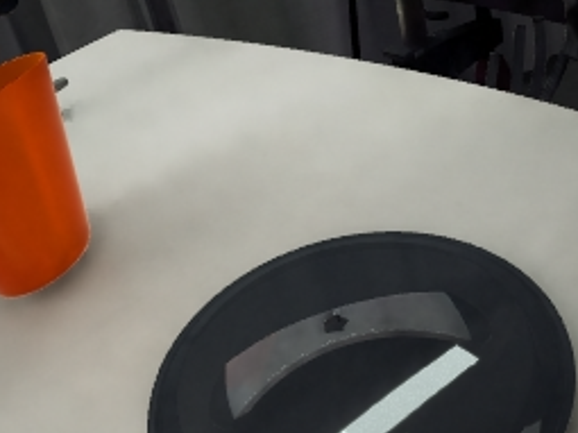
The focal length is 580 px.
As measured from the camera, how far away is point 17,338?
20.1cm

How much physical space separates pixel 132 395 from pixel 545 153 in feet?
0.563

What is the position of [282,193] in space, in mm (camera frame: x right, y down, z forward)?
(-3, -9, 232)

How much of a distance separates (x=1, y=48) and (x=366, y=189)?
1051mm

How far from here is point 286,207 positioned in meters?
0.223

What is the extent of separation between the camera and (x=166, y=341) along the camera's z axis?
177mm

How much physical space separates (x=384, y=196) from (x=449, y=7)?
168.5 cm

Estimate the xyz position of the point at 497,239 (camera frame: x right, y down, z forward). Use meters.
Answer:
(0.065, 0.006, 0.176)

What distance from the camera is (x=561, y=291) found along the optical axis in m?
0.150

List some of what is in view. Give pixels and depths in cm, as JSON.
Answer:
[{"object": "black lid", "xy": [279, 431], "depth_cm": 12.3}, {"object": "orange cup", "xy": [23, 157], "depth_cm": 19.4}]

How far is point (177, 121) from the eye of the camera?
0.335 meters

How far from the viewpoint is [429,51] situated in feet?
1.170

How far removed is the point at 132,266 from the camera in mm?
218

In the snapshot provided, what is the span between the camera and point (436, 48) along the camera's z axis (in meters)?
0.359
